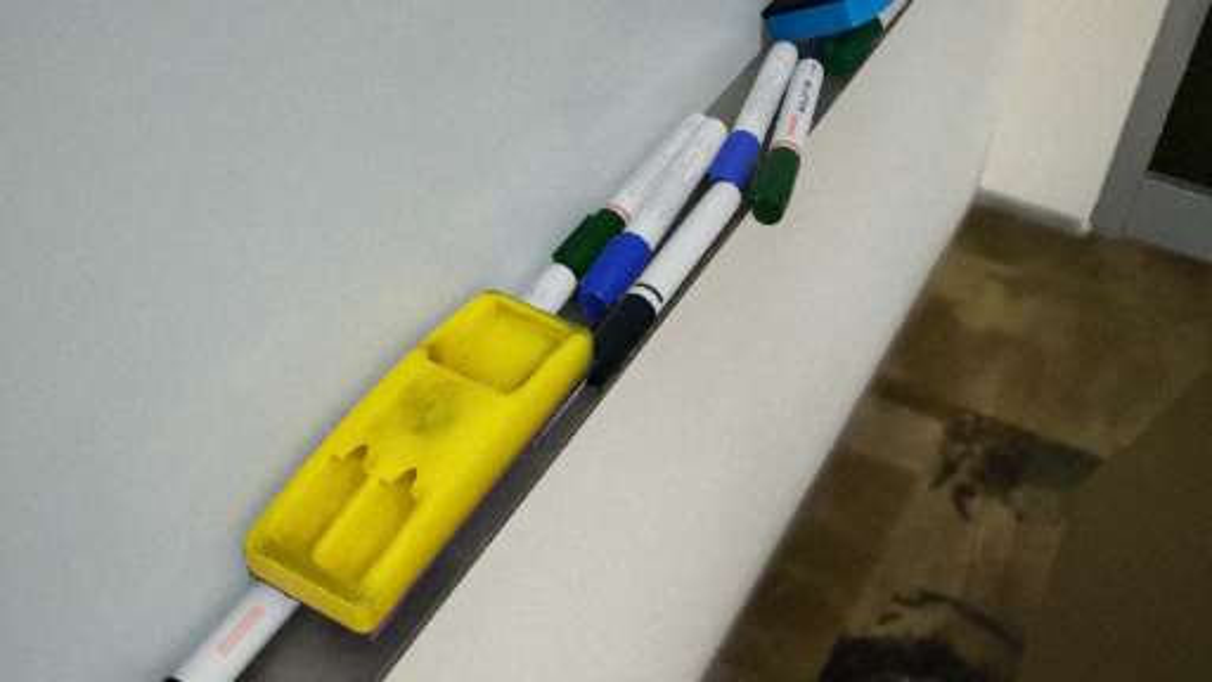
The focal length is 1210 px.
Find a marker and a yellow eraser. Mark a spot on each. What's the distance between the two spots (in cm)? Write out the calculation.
Marker: pixel (801, 110), depth ~ 62.0 cm
Yellow eraser: pixel (330, 560), depth ~ 39.7 cm
Gap across the image ~ 26.9 cm
Depth gap = 62.0 - 39.7 = 22.3 cm
Straight-line distance = sqrt(gap across the image**2 + depth gap**2) = sqrt(26.9**2 + 22.3**2) = 34.9 cm
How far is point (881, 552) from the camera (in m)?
1.444
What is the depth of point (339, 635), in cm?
41.5
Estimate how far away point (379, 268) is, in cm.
41.8
